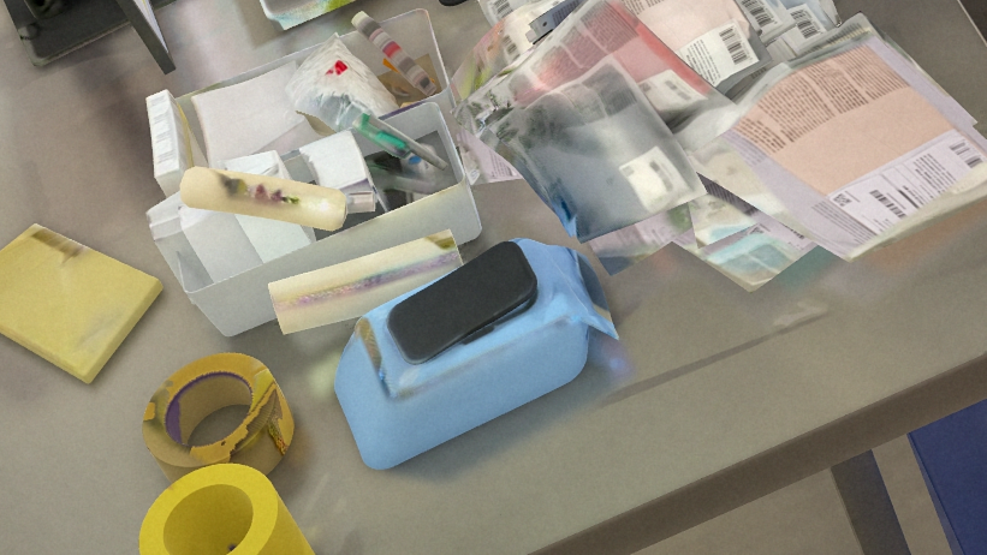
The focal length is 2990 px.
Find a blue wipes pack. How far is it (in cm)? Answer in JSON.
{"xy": [518, 332], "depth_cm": 243.8}
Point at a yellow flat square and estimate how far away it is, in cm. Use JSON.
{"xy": [66, 294], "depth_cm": 271.9}
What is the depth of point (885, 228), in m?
2.418
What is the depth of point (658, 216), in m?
2.519
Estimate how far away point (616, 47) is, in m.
2.591
